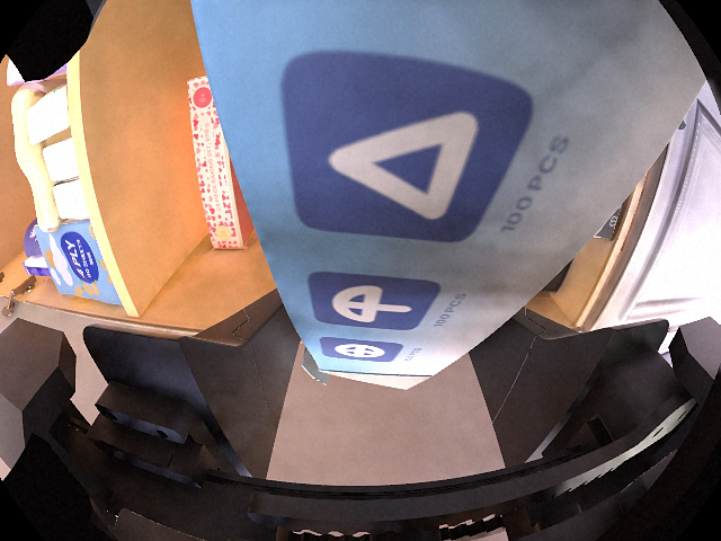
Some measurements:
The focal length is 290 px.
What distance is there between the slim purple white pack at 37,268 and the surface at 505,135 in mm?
about 626 mm
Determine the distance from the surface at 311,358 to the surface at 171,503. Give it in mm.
about 118 mm
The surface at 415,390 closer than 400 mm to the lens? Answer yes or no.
yes
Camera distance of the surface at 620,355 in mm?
about 41 mm
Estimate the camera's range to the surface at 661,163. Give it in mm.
about 168 mm
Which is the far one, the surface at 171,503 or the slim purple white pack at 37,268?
the slim purple white pack at 37,268
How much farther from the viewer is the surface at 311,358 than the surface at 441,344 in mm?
about 61 mm
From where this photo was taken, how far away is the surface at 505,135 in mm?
about 27 mm
